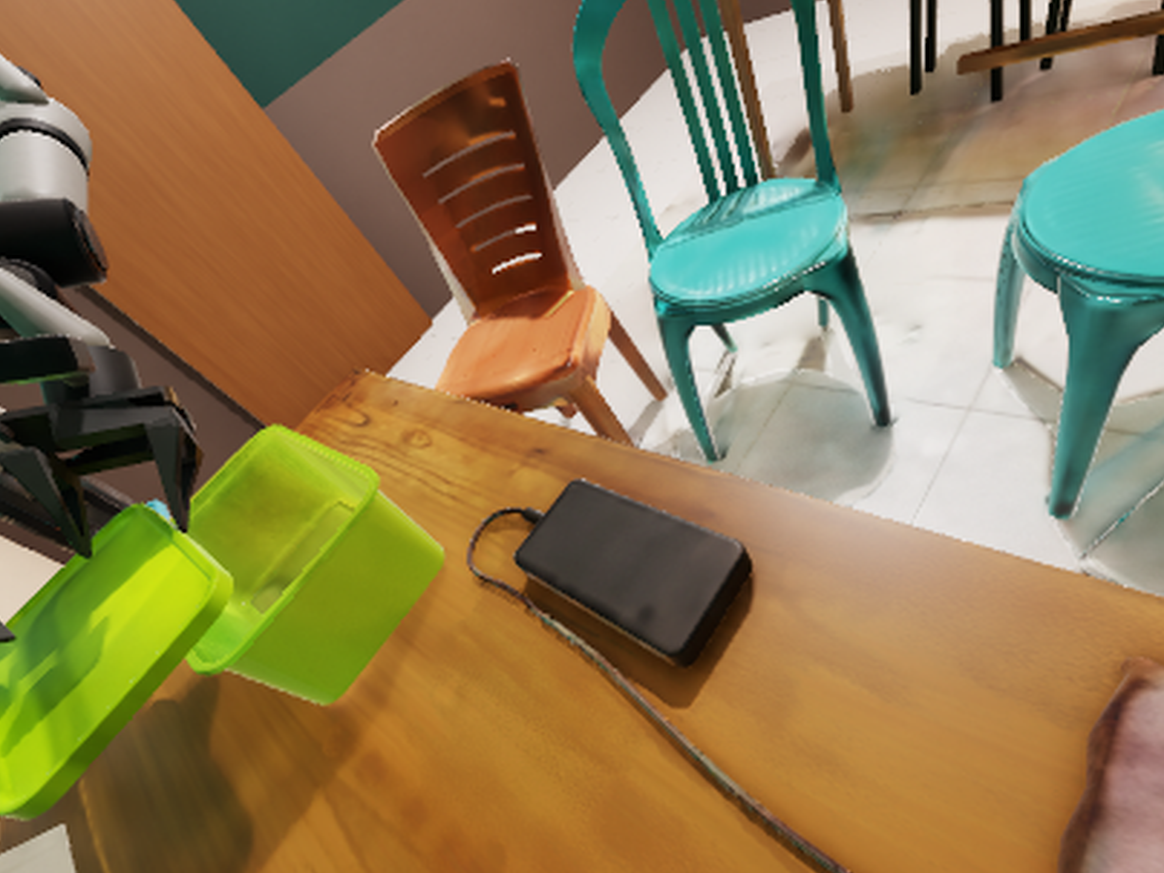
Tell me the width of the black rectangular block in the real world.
roughly 7.8 centimetres

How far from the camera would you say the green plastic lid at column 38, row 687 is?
roughly 37.7 centimetres

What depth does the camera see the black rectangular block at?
roughly 35.8 centimetres

